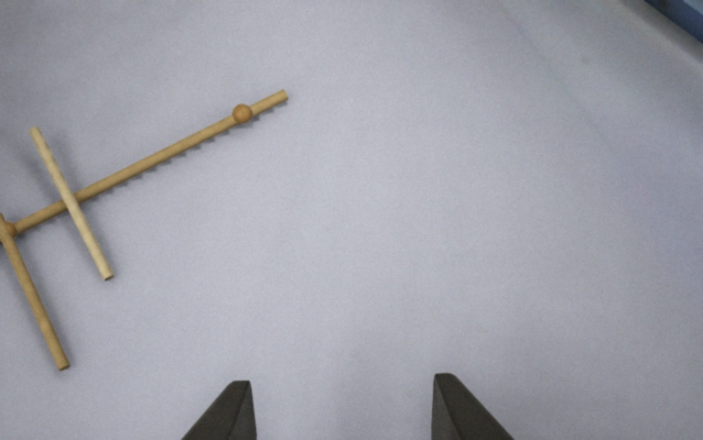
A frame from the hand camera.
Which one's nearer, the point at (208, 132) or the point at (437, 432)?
the point at (437, 432)
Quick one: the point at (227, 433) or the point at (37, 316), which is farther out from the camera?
the point at (37, 316)
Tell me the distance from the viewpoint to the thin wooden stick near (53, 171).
16.6 centimeters
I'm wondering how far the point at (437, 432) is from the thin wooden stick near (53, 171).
10.9 centimeters
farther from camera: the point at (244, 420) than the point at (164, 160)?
no
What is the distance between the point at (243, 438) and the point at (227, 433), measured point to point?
1.2 centimeters
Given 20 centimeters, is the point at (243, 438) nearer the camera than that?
yes
